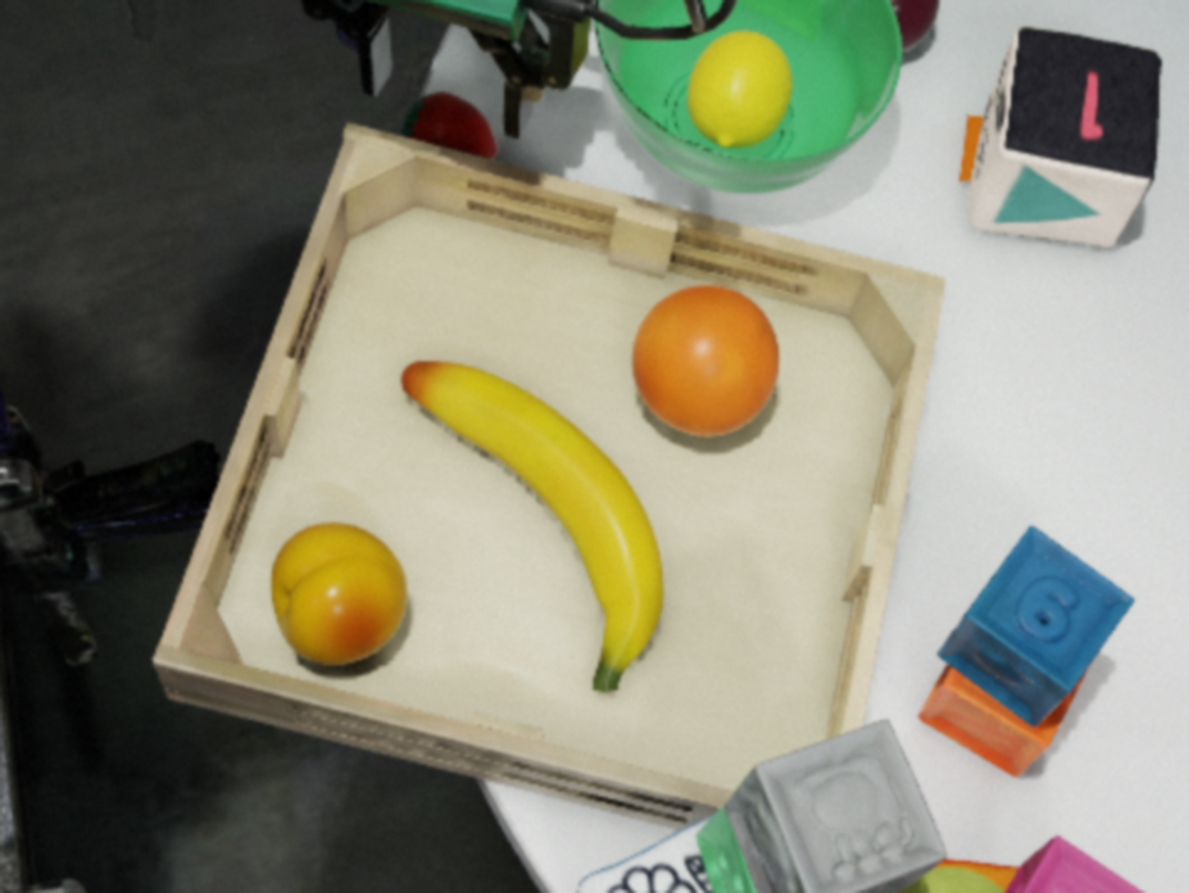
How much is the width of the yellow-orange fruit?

Maybe 2.3 inches.

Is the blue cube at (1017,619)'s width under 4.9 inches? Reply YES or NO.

YES.

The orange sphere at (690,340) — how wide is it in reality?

I'd estimate 2.7 inches.

